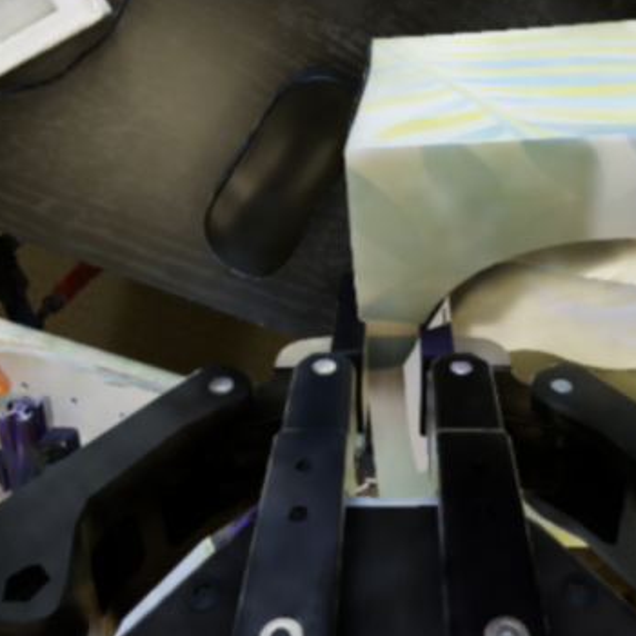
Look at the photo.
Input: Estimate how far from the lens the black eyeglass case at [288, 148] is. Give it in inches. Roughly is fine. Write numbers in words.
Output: Eighteen inches.
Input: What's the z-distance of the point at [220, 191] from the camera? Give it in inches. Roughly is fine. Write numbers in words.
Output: Nineteen inches.
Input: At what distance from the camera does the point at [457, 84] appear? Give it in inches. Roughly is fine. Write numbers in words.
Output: Seven inches.
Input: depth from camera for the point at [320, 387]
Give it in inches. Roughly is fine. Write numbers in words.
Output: Five inches.
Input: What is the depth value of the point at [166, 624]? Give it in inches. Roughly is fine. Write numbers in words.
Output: Four inches.
